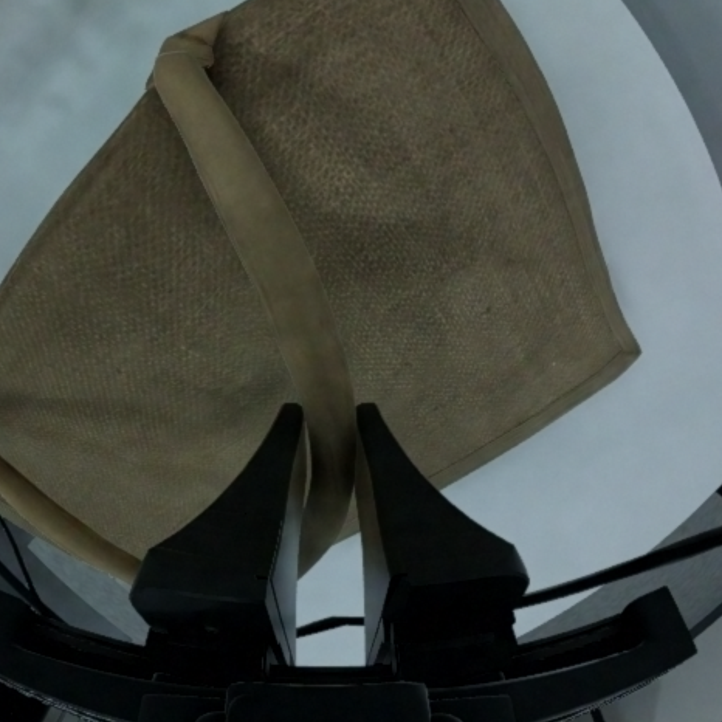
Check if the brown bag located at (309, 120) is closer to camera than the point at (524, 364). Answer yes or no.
yes

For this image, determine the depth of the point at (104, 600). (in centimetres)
134.3

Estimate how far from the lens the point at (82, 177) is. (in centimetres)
8.6

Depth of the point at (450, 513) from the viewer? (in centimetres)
7.3

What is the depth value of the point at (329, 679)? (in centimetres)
5.8

